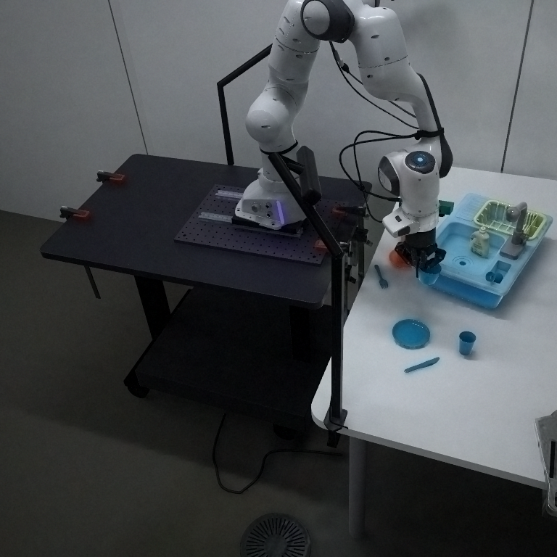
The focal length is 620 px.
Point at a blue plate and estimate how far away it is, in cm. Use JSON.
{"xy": [407, 334], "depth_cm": 164.7}
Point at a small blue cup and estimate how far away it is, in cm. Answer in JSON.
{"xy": [468, 345], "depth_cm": 155.2}
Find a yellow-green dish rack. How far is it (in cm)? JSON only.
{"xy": [505, 205], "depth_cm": 188.1}
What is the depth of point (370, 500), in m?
2.01
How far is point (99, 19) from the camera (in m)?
2.41
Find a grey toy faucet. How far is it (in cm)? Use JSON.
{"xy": [518, 213], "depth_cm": 154.4}
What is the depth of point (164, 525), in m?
1.99
